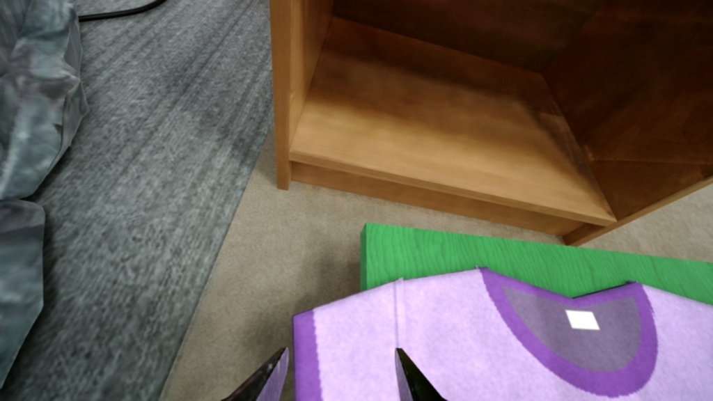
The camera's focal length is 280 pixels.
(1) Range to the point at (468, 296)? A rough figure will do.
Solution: 20 cm
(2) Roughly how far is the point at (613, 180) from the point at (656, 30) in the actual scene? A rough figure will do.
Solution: 17 cm
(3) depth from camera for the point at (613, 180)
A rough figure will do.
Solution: 33 cm
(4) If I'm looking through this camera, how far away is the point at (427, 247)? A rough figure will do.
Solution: 22 cm
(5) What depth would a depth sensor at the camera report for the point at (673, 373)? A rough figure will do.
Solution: 21 cm
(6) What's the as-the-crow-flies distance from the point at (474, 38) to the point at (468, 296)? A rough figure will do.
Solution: 43 cm
